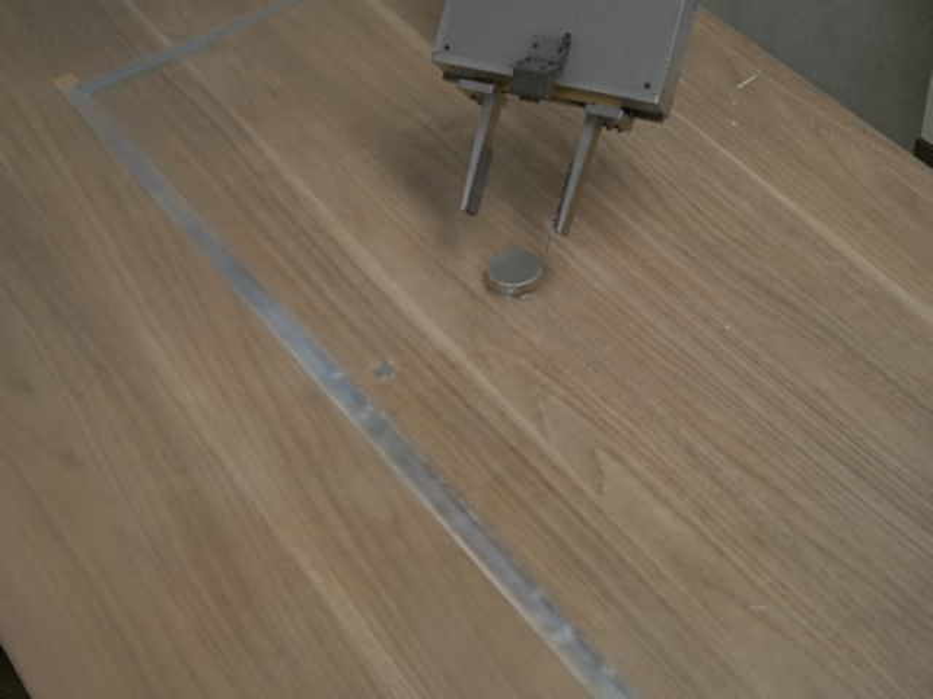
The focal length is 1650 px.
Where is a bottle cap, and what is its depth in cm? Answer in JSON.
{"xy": [510, 274], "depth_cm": 114.9}
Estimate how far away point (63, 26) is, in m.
1.42
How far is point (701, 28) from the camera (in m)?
1.37
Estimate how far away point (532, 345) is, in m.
1.12
